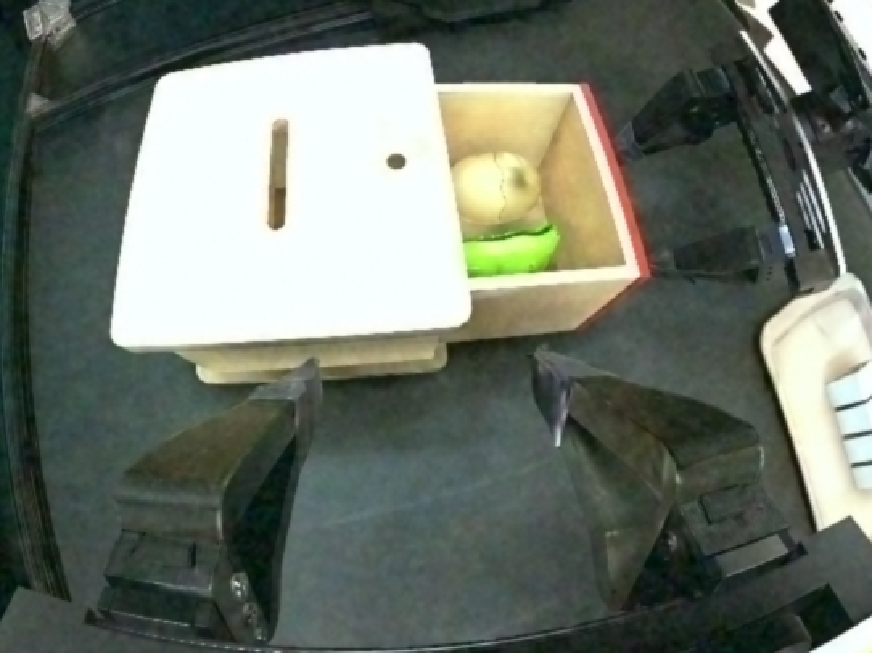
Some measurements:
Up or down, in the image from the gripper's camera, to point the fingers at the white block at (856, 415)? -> down
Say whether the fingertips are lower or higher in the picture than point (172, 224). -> lower
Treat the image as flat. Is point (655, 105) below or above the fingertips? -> above
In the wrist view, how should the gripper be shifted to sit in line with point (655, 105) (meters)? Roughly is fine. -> 0.14 m to the right, 0.07 m up
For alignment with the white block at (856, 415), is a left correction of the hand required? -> no
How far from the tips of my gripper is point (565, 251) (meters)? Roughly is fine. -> 0.16 m
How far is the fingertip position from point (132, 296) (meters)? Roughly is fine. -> 0.13 m
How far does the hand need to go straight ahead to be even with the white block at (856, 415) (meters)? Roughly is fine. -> 0.04 m
